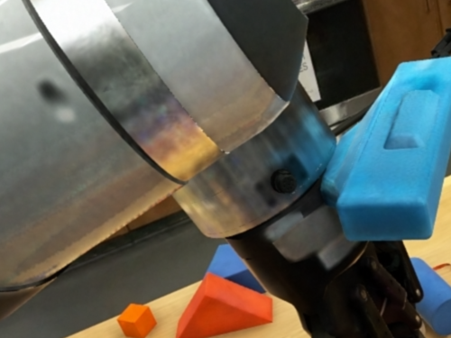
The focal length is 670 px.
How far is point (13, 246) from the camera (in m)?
0.22
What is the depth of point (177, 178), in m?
0.24
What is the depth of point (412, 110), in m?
0.31
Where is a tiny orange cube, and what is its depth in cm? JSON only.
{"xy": [142, 324], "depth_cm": 70.1}
